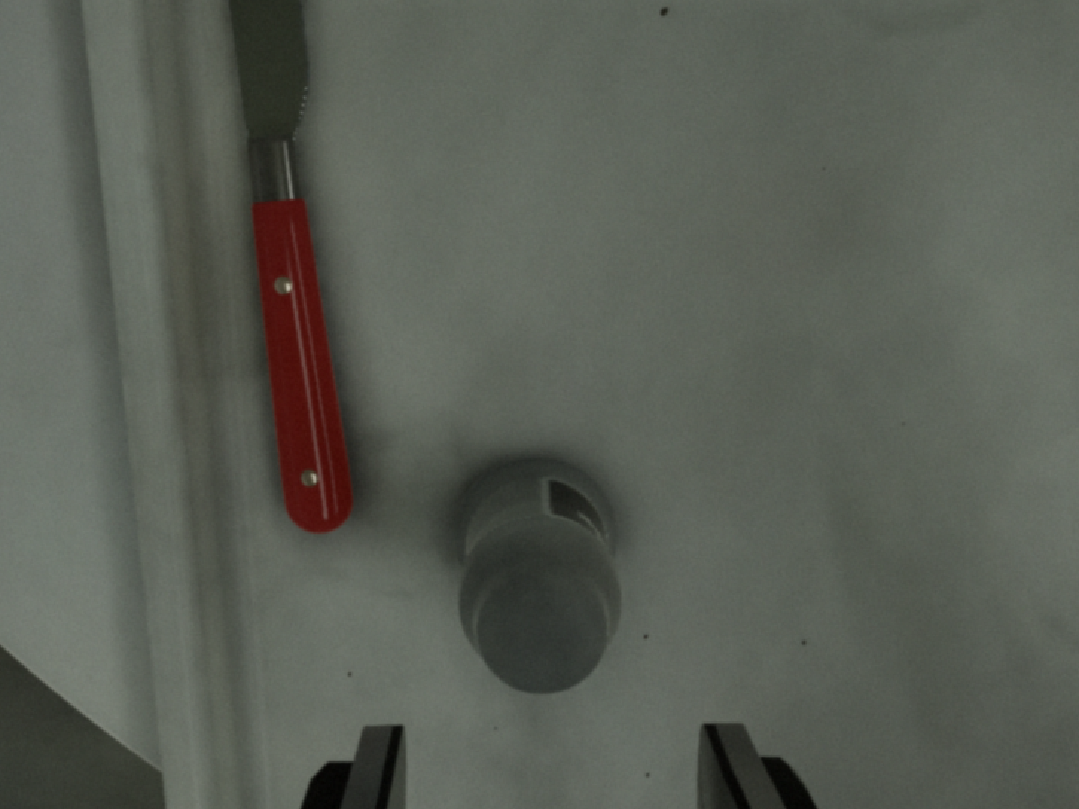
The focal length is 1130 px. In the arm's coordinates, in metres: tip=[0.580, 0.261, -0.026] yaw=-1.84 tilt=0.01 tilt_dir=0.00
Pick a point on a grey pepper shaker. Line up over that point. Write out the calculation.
Grey pepper shaker: pixel (558, 616)
Spot straight below the gripper: (544, 655)
Error right in the picture ≈ 0.003 m
Error up in the picture ≈ 0.009 m
Picture right, in the arm's axes = (cos(yaw), sin(yaw)) = (cos(-1.84), sin(-1.84)) = (-0.266, -0.964)
Picture up, in the arm's axes = (-sin(yaw), cos(yaw)) = (0.964, -0.266)
Move = error right × picture right + error up × picture up = 0.003 × (-0.266, -0.964) + 0.009 × (0.964, -0.266) = (0.008, -0.005) m
Goal = tip + move = (0.580, 0.261) + (0.008, -0.005) = (0.588, 0.256) m
Distance to move = √(0.008² + (-0.005)²) = 0.009 m
Lined up already (within 0.02 m)? 0.009 < 0.02, so yes
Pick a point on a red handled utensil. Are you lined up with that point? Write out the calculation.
Red handled utensil: pixel (322, 504)
Spot straight below the gripper: (544, 655)
Error right in the picture ≈ -0.056 m
Error up in the picture ≈ 0.016 m
Picture right, in the arm's axes = (cos(yaw), sin(yaw)) = (cos(-1.84), sin(-1.84)) = (-0.266, -0.964)
Picture up, in the arm's axes = (-sin(yaw), cos(yaw)) = (0.964, -0.266)
Move = error right × picture right + error up × picture up = -0.056 × (-0.266, -0.964) + 0.016 × (0.964, -0.266) = (0.030, 0.050) m
Goal = tip + move = (0.580, 0.261) + (0.030, 0.050) = (0.610, 0.311) m
Distance to move = √(0.030² + 0.050²) = 0.058 m
Lined up (within 0.02 m)? 0.058 ≥ 0.02, so no
